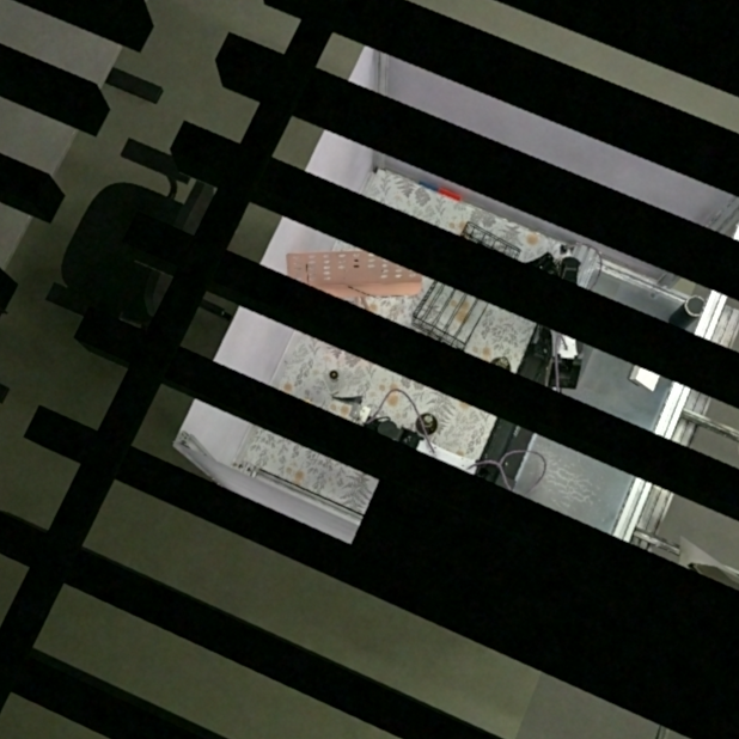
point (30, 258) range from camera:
4.67 metres
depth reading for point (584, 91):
1.66 metres
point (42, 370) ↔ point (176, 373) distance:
3.18 metres
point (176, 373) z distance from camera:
1.57 metres
